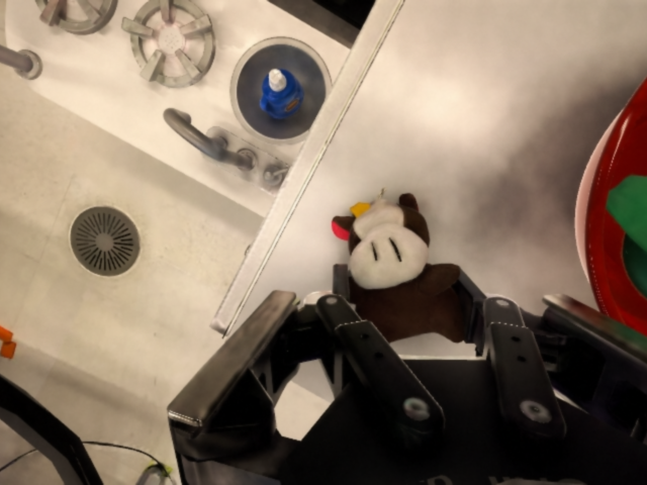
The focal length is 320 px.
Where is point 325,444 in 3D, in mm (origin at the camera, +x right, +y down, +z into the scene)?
(0, 44, 70)

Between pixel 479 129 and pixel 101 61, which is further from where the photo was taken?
pixel 101 61

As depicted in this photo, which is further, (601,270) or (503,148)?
(503,148)

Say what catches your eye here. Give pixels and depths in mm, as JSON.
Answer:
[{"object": "tap spout", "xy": [195, 139], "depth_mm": 380}, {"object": "blue bottle", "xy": [278, 100], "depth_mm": 493}]

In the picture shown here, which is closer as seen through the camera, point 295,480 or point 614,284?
point 295,480

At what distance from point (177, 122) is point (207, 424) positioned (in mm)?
381

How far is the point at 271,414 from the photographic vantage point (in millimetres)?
75

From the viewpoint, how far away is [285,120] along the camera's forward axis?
584 mm

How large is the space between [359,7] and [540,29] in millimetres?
829

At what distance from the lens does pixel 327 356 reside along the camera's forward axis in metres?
0.124

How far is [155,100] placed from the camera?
53.0cm

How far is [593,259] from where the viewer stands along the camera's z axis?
0.117 m

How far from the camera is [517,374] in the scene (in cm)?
8.0

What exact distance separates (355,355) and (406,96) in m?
0.130

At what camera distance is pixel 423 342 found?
18.2 cm

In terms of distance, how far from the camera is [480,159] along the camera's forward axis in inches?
6.47

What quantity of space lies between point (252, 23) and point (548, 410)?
0.598 m

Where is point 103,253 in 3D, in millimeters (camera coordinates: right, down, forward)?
(-706, 35, 1040)
